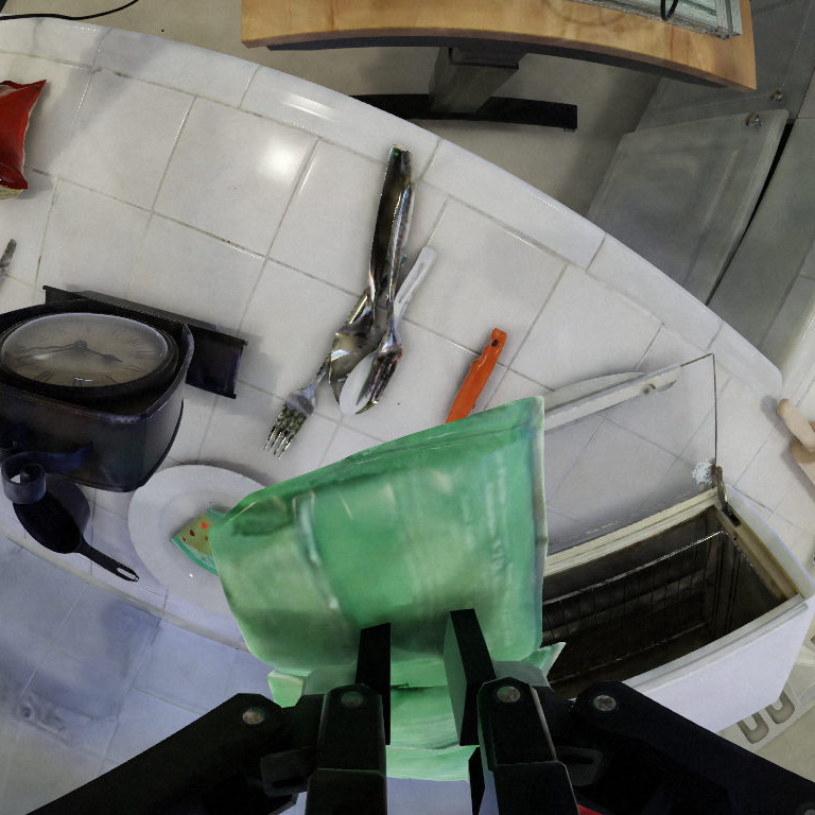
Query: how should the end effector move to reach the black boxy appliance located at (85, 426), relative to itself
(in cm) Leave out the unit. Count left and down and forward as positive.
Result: (+17.4, -3.6, +10.2)
